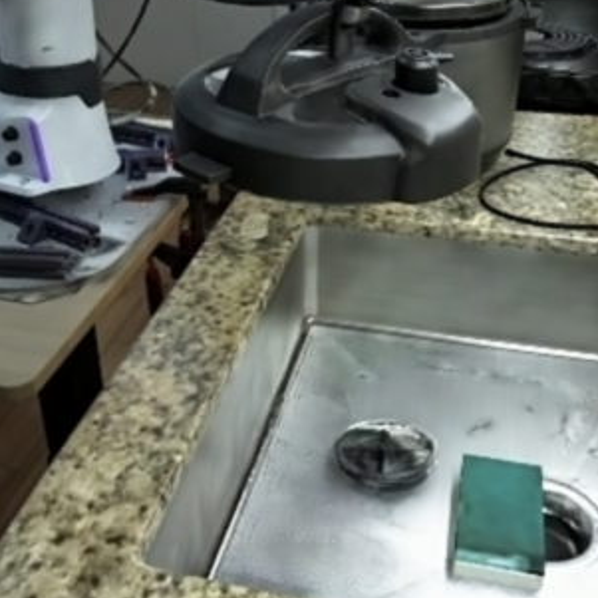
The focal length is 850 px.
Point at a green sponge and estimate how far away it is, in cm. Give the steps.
Location: (483, 511)
Edge pixels: (456, 518), (544, 526)
Size in the image = sqrt((544 - 456)^2 + (526 - 518)^2) = 88 px
Real size: about 7.3 cm
Distance = focal length * real size / size in the image = 850 * 7.3 / 88 = 70.5 cm
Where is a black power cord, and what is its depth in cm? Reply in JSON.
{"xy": [563, 225], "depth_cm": 91.5}
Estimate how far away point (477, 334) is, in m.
0.995
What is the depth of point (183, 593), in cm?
51.4
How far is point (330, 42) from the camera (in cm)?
58.9
